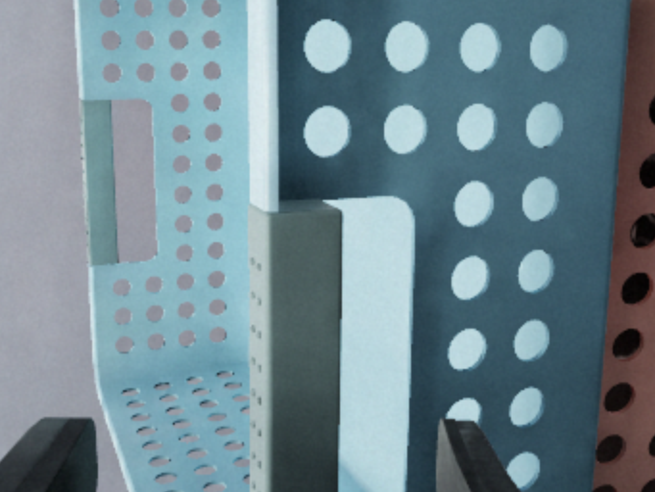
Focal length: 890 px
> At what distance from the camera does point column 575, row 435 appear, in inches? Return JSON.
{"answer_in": 7.7}
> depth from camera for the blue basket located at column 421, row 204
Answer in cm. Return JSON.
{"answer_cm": 16.6}
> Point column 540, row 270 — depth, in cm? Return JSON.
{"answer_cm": 21.4}
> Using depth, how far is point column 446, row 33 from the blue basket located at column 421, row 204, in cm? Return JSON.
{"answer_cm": 3.1}
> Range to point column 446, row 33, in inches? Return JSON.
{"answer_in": 6.3}
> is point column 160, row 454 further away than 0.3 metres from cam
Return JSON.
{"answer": true}
